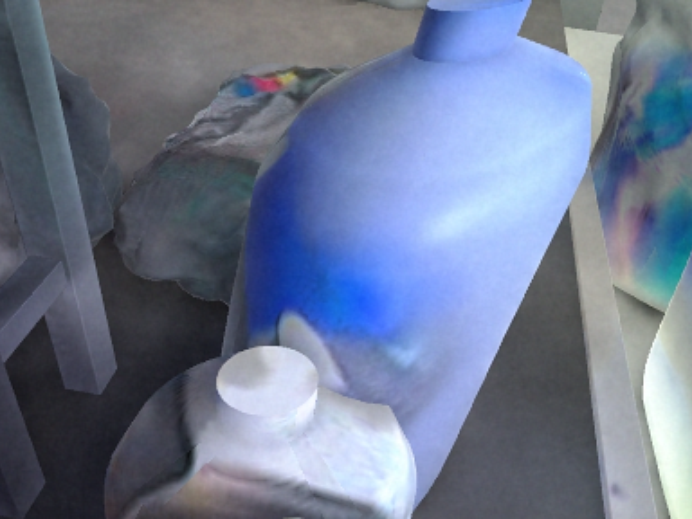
For the spot at (x=316, y=119) and the spot at (x=530, y=186), which is farther from the camera? Answer in JSON.
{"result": "spot at (x=316, y=119)"}

For the blue container at (x=453, y=206) and the spot at (x=170, y=336), which is farther from the camera? Answer in JSON.
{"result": "spot at (x=170, y=336)"}

For the spot at (x=301, y=87) and the spot at (x=173, y=451), which is farther from the camera? Answer in JSON.
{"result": "spot at (x=301, y=87)"}

Compute the depth of the spot at (x=164, y=433) in camera coordinates. (Unit: mm) Answer in JSON.
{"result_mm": 442}

Please report the distance between the lens and the spot at (x=366, y=352). (Unit: mm) Answer in JSON.
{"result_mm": 432}

